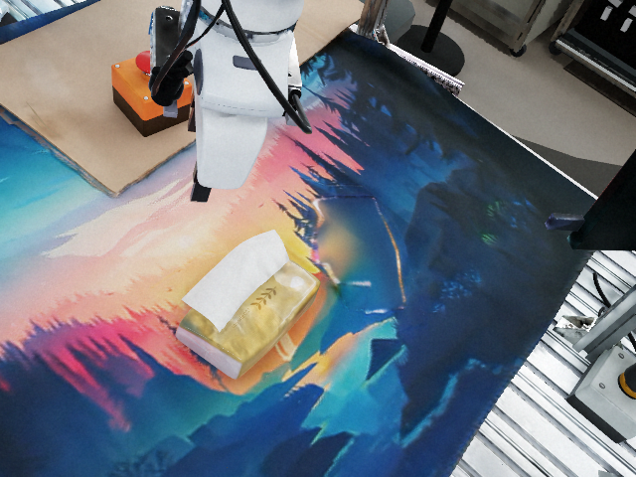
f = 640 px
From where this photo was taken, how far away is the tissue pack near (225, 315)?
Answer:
Approx. 64.1cm.
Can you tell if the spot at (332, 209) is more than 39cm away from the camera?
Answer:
Yes.
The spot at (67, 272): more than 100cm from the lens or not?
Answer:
No.
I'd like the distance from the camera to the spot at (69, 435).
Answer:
Approx. 59.3cm.
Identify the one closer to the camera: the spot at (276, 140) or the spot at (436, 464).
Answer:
The spot at (436, 464).
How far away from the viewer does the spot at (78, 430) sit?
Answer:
Approx. 59.7cm.
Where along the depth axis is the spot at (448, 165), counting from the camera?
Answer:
Approx. 93.5cm.
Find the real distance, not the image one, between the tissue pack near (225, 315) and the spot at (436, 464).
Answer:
Approx. 26.3cm.
